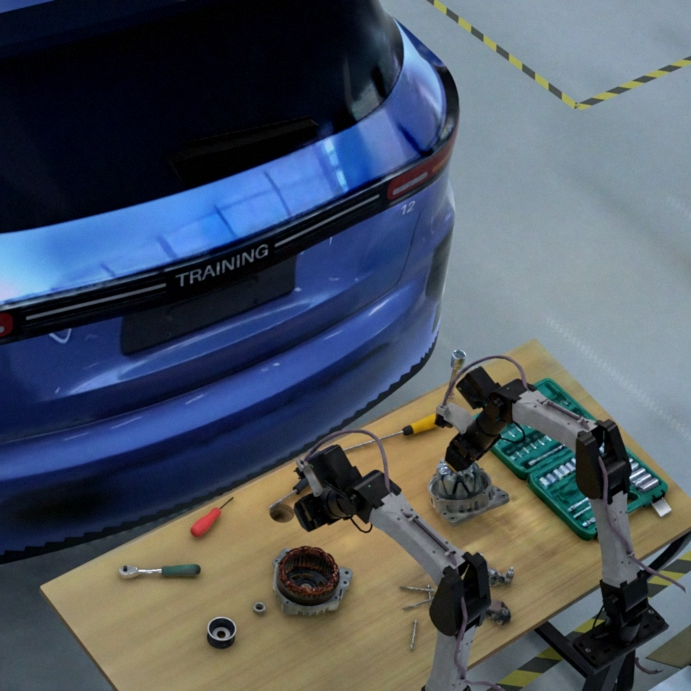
1. Which object, the point at (58, 556) or the black pulley at (228, 629), has more distance to the camera? Answer in JSON.
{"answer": "point at (58, 556)"}
2. Is the green handled ratchet at (177, 570) nearer to the point the photo was taken from than the point at (36, 566)? Answer in JSON.
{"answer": true}
3. What's the range from the camera to the grey alternator component at (459, 493)? I need it in metres. Answer in JSON.
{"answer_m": 3.52}
4. Distance from camera: which is greater, the point at (616, 584) or the point at (571, 395)? Answer in JSON.
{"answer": "point at (571, 395)"}
5. Give me the direct distance from the grey alternator component at (459, 493) to the point at (556, 617). I need it in metres. Answer in JSON.
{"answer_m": 0.97}
6. Camera-to-point at (509, 571) range? I need it in metres. Answer in JSON.
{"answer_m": 3.44}
7. Report the point-to-point distance between the green handled ratchet at (177, 570) and the black pulley at (228, 629). I need it in metres. Answer in JSON.
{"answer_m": 0.17}
8. The point at (556, 617) or the point at (326, 525), which one's closer? Answer in JSON.
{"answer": "point at (326, 525)"}
